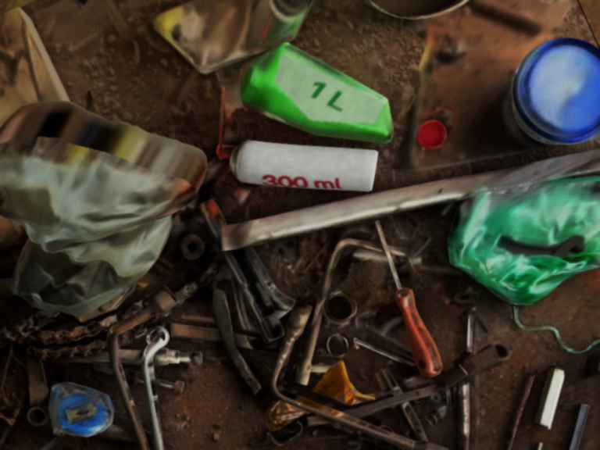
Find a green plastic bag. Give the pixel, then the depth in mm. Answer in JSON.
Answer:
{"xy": [561, 240], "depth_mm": 1356}

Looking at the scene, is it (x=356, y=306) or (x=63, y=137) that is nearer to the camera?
(x=63, y=137)

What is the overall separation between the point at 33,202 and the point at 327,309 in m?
0.36

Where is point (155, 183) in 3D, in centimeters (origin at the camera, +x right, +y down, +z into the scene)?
(-16.3, -4.6, 128.6)

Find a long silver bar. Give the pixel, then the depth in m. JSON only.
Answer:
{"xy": [331, 216], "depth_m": 1.362}

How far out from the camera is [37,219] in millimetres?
1229

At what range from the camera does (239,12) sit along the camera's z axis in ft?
4.53

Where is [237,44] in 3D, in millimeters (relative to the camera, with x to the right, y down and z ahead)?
(-75, -217, 1377)

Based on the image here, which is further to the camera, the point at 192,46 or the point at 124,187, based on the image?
the point at 192,46

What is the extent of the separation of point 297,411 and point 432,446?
0.16 m

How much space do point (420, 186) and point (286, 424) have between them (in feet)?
1.07

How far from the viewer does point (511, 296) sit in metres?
1.37

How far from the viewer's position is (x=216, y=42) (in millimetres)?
1378

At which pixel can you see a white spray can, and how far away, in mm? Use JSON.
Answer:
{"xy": [298, 172], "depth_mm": 1349}

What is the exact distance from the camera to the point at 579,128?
4.394ft

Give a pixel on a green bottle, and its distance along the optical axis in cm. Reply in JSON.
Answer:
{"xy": [312, 101], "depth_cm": 135.3}

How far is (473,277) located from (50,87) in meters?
0.55

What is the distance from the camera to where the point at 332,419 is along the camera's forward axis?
4.413 feet

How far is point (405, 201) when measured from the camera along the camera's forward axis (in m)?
1.37

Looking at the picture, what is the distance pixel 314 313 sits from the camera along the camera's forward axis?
136.9cm

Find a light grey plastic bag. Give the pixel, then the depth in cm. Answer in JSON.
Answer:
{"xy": [69, 186], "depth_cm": 123.9}
